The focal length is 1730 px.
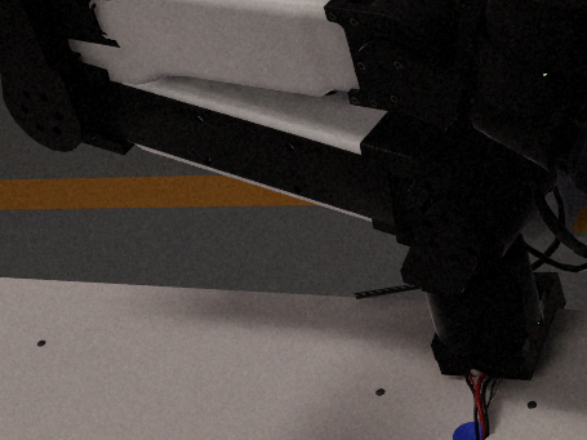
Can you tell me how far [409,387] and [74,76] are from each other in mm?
257

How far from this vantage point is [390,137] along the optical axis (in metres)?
0.900

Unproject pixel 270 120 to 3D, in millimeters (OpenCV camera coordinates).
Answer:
(-12, -53, 932)

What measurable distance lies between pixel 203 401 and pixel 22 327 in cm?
16.0

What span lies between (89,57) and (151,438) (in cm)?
21.8

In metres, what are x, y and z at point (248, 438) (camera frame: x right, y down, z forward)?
(-0.025, 0.122, 0.977)

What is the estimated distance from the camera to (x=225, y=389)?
101.5 centimetres

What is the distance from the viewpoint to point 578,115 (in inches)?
31.45

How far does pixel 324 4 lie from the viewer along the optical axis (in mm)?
860

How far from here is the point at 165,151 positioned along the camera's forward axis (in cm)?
99.6

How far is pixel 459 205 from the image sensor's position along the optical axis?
872mm

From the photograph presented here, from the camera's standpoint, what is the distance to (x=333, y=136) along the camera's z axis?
0.912 metres

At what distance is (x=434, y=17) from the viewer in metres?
0.834

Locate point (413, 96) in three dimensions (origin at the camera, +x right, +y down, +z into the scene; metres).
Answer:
(0.058, -0.061, 0.842)

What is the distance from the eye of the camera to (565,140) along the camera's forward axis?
813 mm
